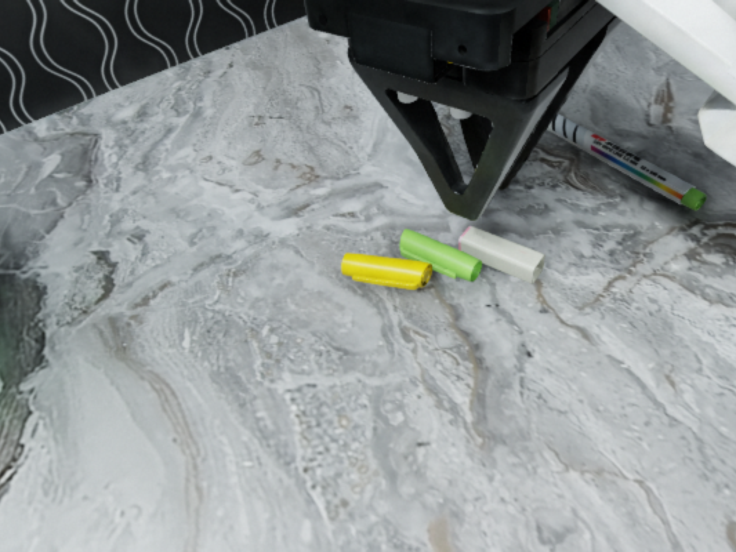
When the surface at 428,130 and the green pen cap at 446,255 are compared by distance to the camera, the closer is the surface at 428,130.
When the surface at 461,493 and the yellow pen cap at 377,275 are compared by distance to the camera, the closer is the surface at 461,493.
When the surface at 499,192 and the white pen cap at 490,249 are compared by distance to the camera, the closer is the white pen cap at 490,249.
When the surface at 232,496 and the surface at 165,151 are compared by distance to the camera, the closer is the surface at 232,496.
